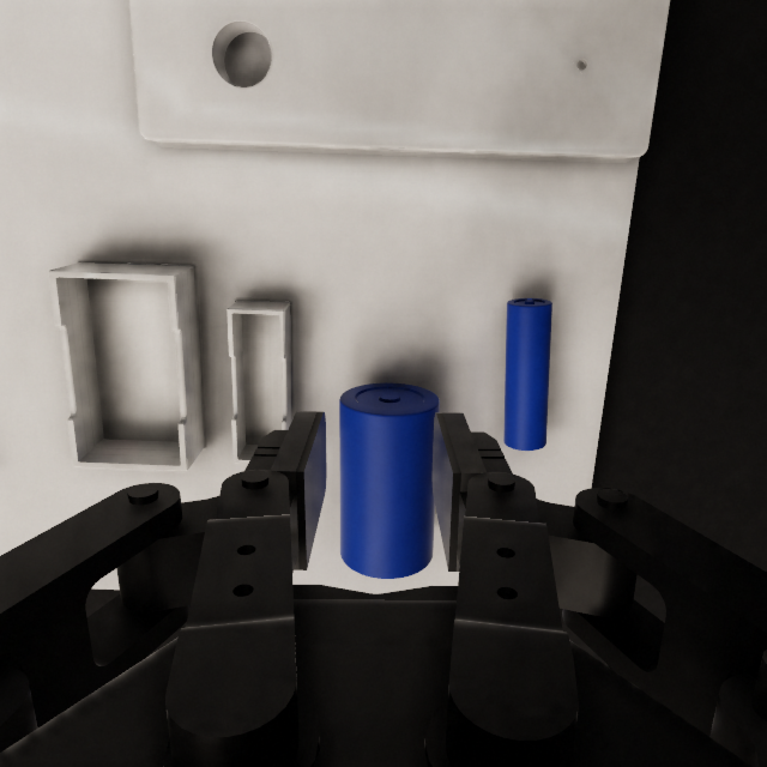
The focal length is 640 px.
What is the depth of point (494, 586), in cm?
7.9
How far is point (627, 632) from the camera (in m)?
0.108
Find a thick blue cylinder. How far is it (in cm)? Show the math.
Pixel: (370, 523)
Endpoints: (389, 383), (389, 578)
Size in pixels = 578 - 383 = 195 px
Real size ~ 6.5 cm
Depth = focal length * real size / size in pixels = 640 * 6.5 / 195 = 21.3 cm
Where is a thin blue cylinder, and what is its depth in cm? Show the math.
Pixel: (519, 325)
Endpoints: (523, 450), (529, 298)
Size in pixels = sqrt((529 - 523)**2 + (450 - 298)**2) = 152 px
Real size ~ 5.1 cm
Depth = focal length * real size / size in pixels = 640 * 5.1 / 152 = 21.5 cm
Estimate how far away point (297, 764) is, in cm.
6.1
